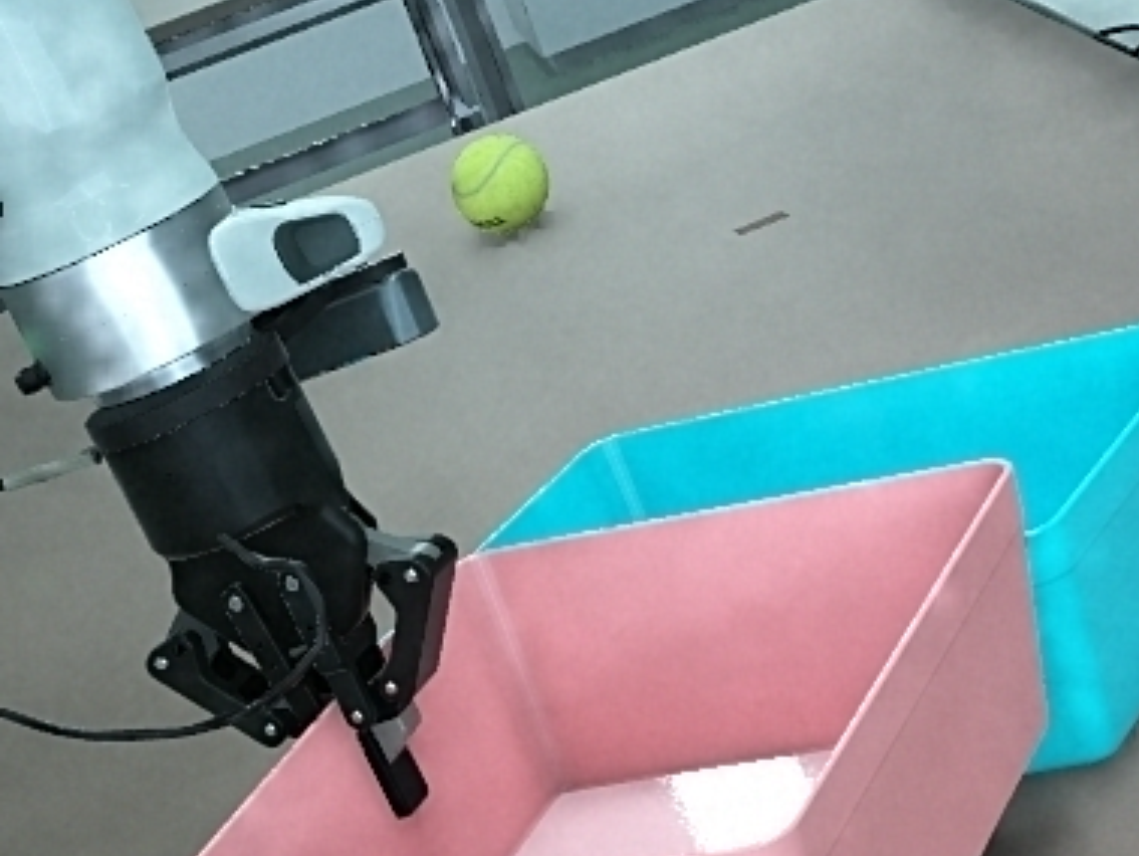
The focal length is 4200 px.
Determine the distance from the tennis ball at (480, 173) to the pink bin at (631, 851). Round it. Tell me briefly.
Just about 5 ft.
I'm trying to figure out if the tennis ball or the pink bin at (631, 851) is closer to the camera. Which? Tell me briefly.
Closer: the pink bin
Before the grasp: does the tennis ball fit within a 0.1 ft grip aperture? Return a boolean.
False
